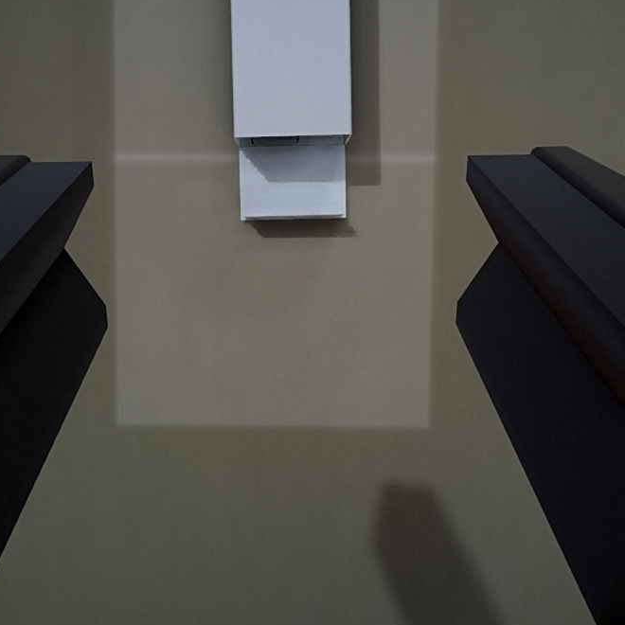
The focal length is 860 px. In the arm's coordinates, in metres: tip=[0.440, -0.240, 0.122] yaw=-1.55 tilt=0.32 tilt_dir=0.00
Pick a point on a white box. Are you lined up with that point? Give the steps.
White box: pixel (303, 100)
Spot straight below the gripper: (279, 242)
Offset right in the picture ≈ 0.006 m
Offset up in the picture ≈ 0.035 m
Picture right, in the arm's axes = (cos(yaw), sin(yaw)) = (cos(-1.55), sin(-1.55)) = (0.021, -1.000)
Picture up, in the arm's axes = (-sin(yaw), cos(yaw)) = (1.000, 0.021)
Move = offset right × picture right + offset up × picture up = 0.006 × (0.021, -1.000) + 0.035 × (1.000, 0.021) = (0.035, -0.005) m
Target = tip + move = (0.440, -0.240) + (0.035, -0.005) = (0.475, -0.245) m
Distance to move = √(0.035² + (-0.005)²) = 0.035 m
Lined up (within 0.02 m)? 0.035 ≥ 0.02, so no
